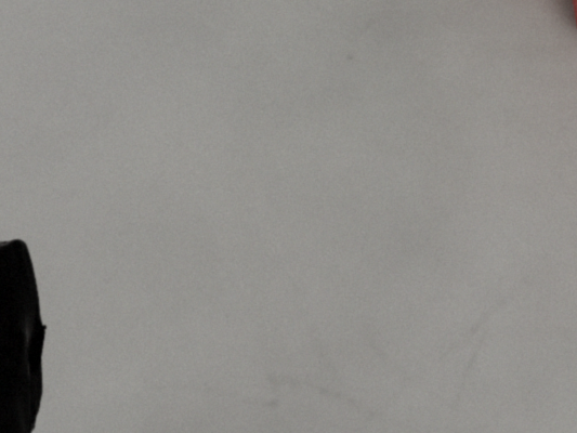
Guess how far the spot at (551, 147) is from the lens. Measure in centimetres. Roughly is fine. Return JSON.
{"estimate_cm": 19}

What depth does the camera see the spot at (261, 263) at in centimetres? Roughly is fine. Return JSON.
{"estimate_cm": 19}

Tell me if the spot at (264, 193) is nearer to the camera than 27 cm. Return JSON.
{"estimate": true}

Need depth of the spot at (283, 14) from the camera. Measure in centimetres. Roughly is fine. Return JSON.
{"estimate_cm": 22}

